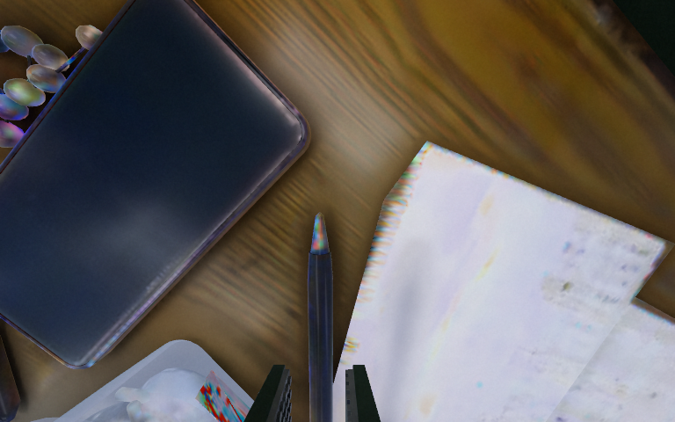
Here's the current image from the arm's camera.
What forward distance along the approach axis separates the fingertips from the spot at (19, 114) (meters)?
0.010 meters
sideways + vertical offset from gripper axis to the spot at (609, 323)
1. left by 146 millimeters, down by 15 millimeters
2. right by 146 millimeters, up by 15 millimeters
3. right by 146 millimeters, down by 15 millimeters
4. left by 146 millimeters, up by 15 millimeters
2
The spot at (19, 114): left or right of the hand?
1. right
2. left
2
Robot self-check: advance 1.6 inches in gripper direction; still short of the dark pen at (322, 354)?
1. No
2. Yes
1
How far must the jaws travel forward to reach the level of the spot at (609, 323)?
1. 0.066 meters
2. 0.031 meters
2
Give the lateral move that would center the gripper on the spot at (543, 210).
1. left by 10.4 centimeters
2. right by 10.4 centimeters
2
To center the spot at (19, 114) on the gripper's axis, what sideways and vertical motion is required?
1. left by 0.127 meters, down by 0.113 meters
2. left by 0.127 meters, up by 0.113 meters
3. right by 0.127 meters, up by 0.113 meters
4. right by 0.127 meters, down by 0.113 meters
2
